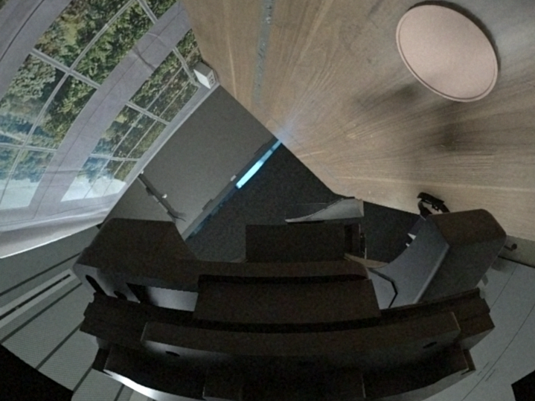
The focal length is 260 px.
The axial distance from the jaws to the pink round coaster near x=463, y=53 is 70 millimeters.
The left/right gap between the gripper fingers and the pink round coaster near x=463, y=53 measures 131 millimeters right.
In the wrist view, the vertical jog that puts the tool tip in line with the pink round coaster near x=463, y=53 is 125 millimeters up.
